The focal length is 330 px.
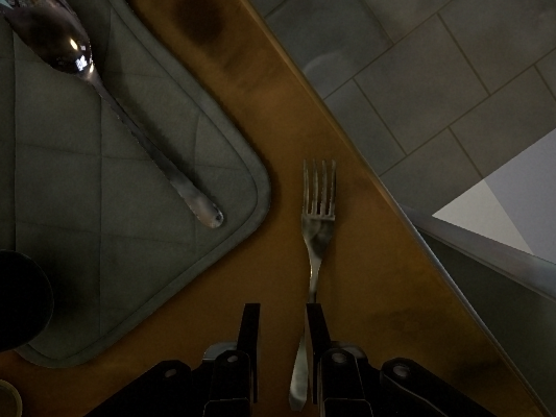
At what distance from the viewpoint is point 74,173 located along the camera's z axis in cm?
20.5

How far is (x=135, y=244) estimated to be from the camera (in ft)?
0.699

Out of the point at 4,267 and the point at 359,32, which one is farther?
the point at 359,32

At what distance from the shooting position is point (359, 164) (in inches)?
8.32

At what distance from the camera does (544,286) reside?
349 mm

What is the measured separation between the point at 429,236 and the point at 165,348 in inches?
21.83

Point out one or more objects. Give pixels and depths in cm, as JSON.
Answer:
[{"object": "spoon", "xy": [50, 33], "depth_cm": 19.0}, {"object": "fork", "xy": [321, 232], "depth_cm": 21.5}]

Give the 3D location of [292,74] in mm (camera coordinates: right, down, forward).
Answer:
(9, -83, 203)

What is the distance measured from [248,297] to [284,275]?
0.029 metres

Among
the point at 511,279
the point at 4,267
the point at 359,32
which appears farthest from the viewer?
the point at 359,32

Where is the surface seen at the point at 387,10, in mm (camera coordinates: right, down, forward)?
(340, -612, 1006)

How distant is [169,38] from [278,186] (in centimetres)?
11.2

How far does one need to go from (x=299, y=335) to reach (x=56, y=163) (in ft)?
0.641

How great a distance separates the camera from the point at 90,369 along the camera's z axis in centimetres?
23.5

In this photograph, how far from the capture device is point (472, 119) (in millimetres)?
1050

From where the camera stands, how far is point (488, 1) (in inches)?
39.21

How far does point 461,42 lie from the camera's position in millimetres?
1015

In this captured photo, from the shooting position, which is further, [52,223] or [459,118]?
[459,118]
